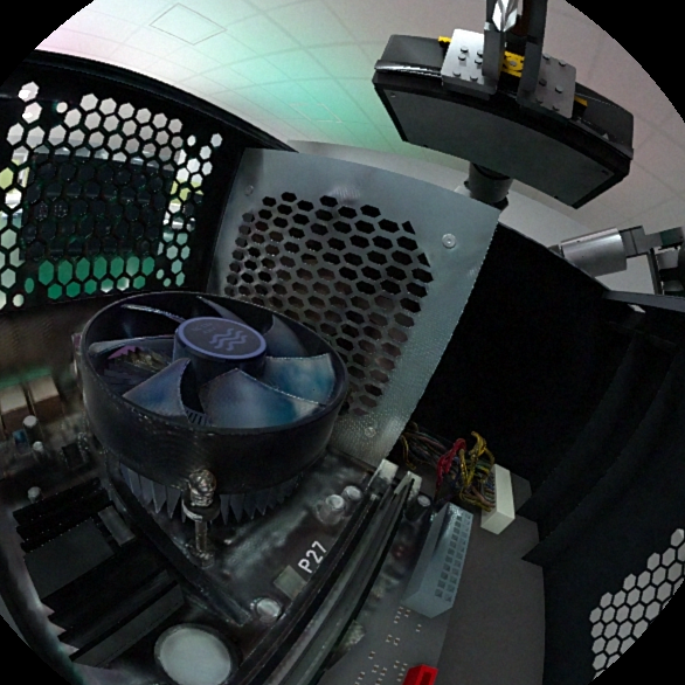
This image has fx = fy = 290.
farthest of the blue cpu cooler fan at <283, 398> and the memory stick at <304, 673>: blue cpu cooler fan
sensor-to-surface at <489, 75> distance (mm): 79
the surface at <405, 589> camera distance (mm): 79
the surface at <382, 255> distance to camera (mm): 129
